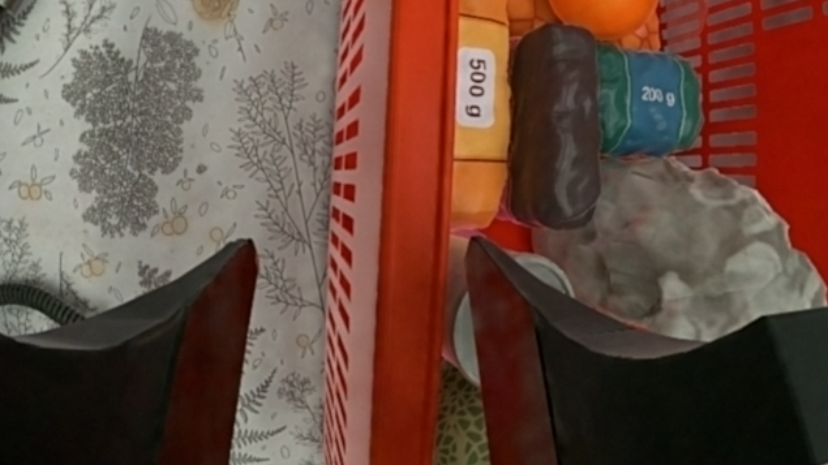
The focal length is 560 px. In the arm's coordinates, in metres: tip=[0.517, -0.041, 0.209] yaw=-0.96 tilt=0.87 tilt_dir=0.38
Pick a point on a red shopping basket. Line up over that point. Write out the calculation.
Red shopping basket: at (410, 8)
Going straight down, the gripper lands at: (281, 194)
Gap right in the image ≈ 0.003 m
Gap up in the image ≈ 0.052 m
Image right, in the arm's axes = (cos(yaw), sin(yaw)) = (cos(-0.96), sin(-0.96)) = (0.574, -0.819)
Image up, in the arm's axes = (-sin(yaw), cos(yaw)) = (0.819, 0.574)
Move = gap right × image right + gap up × image up = 0.003 × (0.574, -0.819) + 0.052 × (0.819, 0.574) = (0.044, 0.027) m
Target = tip + move = (0.517, -0.041) + (0.044, 0.027) = (0.561, -0.014) m
Length of the move = √(0.044² + 0.027²) = 0.052 m
Lined up to begin with (within 0.02 m)? 0.052 ≥ 0.02, so no
